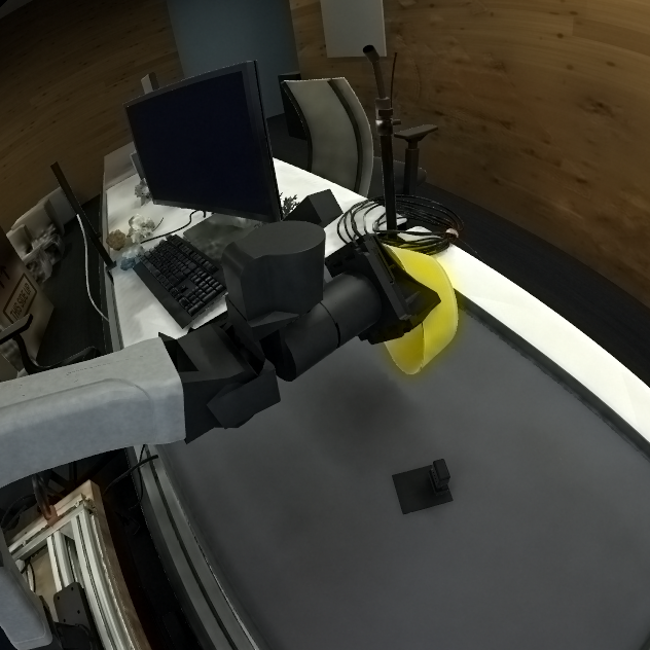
**Question:** Please determine whether the black keyboard at pixel (173,262) is closer to the camera than the spot at (607,219).
**Answer:** Yes

**Question:** Please determine whether the spot at (156,528) is closer to the camera than the spot at (347,153).
**Answer:** Yes

**Question:** Please determine whether the coiled black cable at pixel (447,236) is closer to the camera than the spot at (143,528).
**Answer:** Yes

**Question:** Please determine whether the spot at (544,356) is closer to the camera than the black monitor at pixel (182,122).
**Answer:** Yes

**Question:** Please determine whether the spot at (175,287) is closer to the camera than the spot at (264,192).
**Answer:** No

**Question:** how far is it the spot at (347,153) to the coiled black cable at pixel (447,236)
**Answer:** 985 millimeters

**Question:** What distance separates the black keyboard at pixel (173,262) from the black monitor at pixel (182,122)?
**Answer:** 368 millimeters

